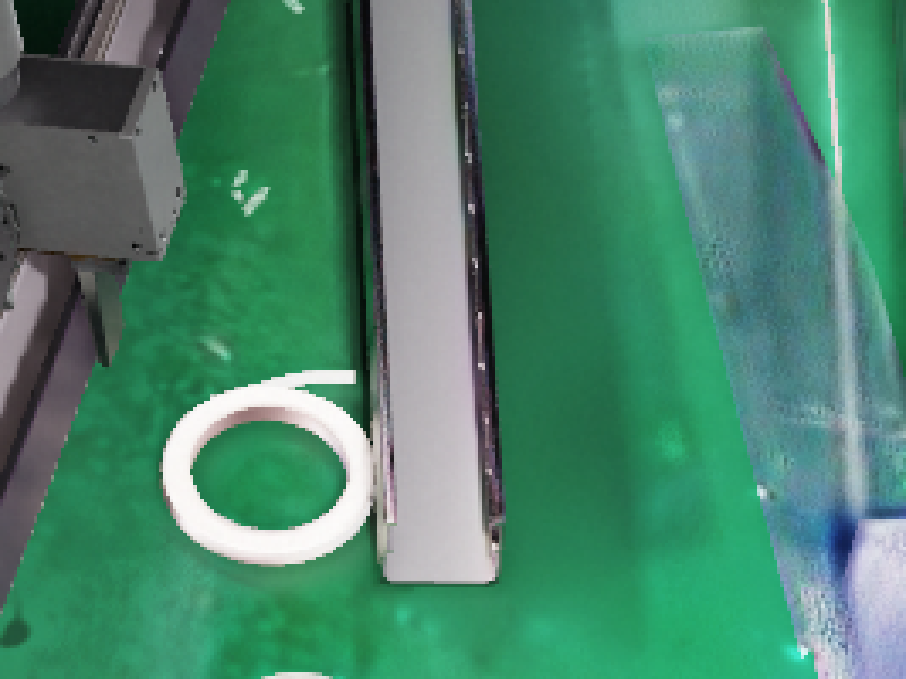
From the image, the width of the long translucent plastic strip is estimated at 0.1 m.
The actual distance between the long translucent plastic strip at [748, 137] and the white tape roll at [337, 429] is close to 0.3 m.
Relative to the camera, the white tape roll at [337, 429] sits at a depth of 2.6 m.
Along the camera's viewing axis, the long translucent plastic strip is 2.7 m out.
